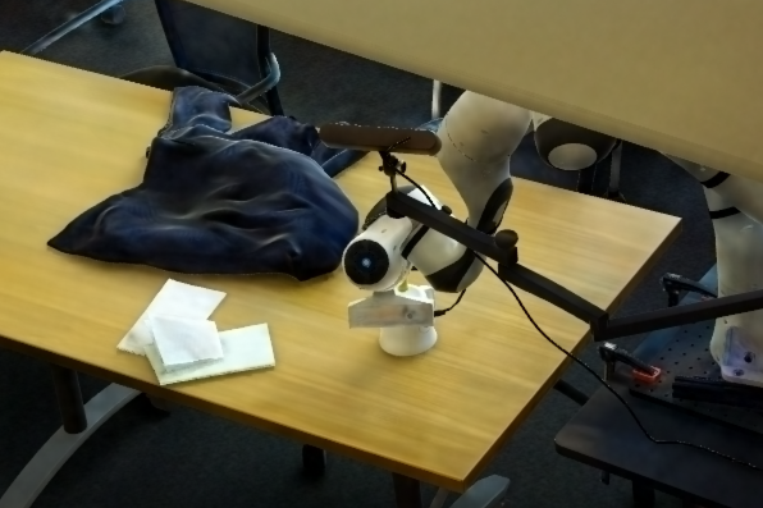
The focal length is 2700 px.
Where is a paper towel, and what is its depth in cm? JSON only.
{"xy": [182, 334], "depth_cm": 450.6}
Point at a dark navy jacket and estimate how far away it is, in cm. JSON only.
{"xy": [215, 197], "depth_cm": 479.8}
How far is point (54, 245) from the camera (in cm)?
481.9
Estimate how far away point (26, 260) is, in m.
4.803
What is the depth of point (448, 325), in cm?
449.5
